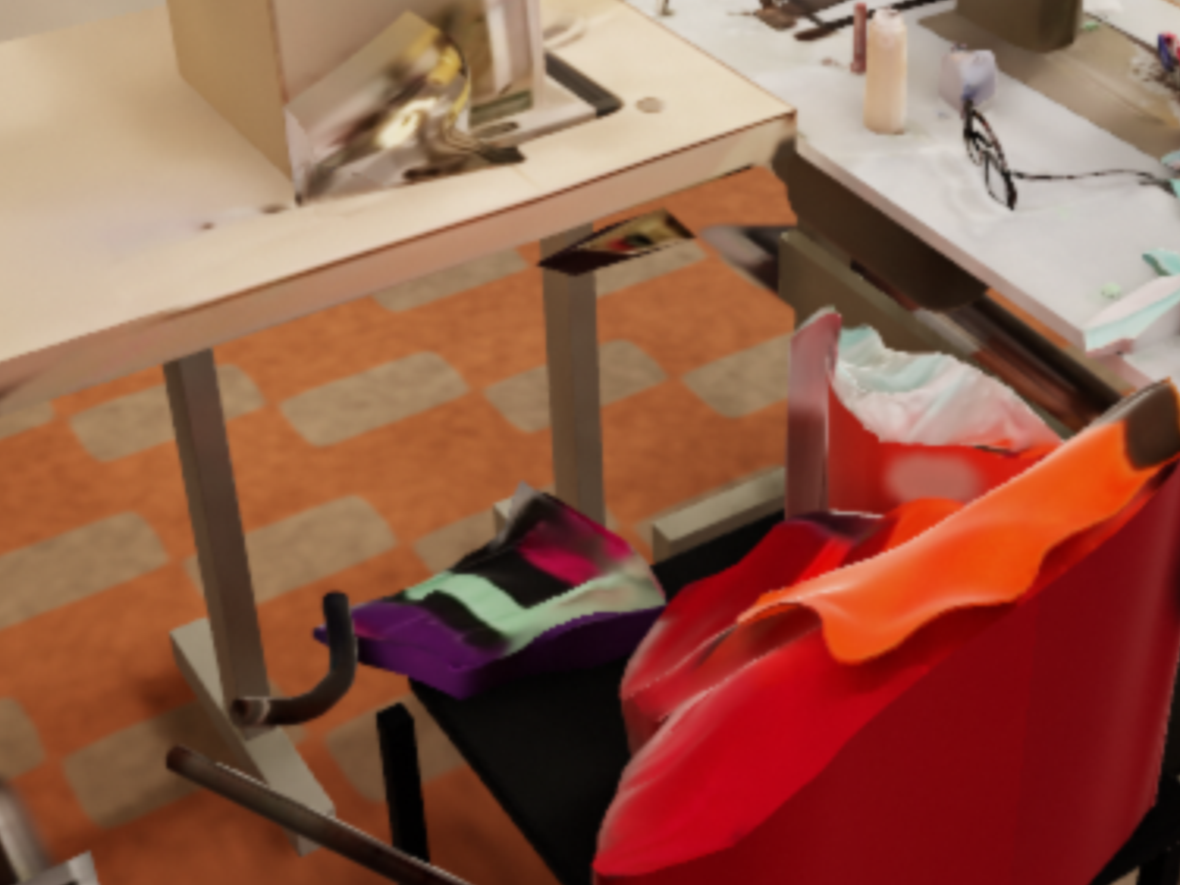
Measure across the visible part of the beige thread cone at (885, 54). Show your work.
Physical span ≈ 11.8 cm
Opposite edges: (885, 9), (885, 134)
Apparent span = 134 − 9 = 125 px
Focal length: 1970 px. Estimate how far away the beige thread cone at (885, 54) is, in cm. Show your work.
Depth = focal length × physical span / apparent span = 1970 × 11.8 / 125 = 186.0 cm
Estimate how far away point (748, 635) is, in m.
1.383
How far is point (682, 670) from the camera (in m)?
1.387
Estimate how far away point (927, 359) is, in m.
1.648
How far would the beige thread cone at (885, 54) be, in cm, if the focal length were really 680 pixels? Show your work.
Depth = focal length × physical span / apparent span = 680 × 11.8 / 125 = 64.2 cm
